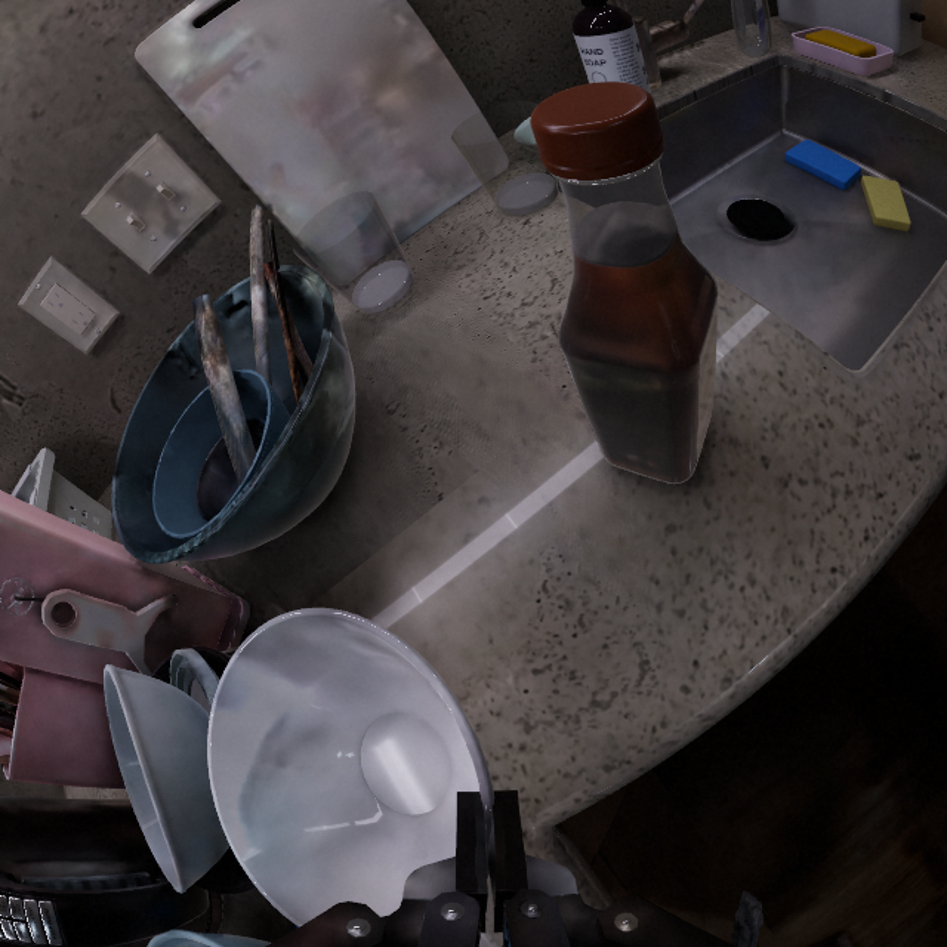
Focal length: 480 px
**Question:** What is the depth gap between the gripper fingertips and the brown bottle seen at x=623, y=249, along the approach direction only? (Unit: centimetres) Answer in JSON.
**Answer:** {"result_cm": 4.9}

**Question:** how far to the peeler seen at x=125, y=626 from the fingertips
(Unit: centimetres) Answer in JSON.
**Answer:** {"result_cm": 28.9}

**Question:** What move in the plane normal to the approach direction makes the tool tip face the brown bottle seen at x=623, y=249 head-on? (Unit: centimetres) Answer in JSON. Count right and up as positive.
**Answer:** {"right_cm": 4.6, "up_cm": 16.8}

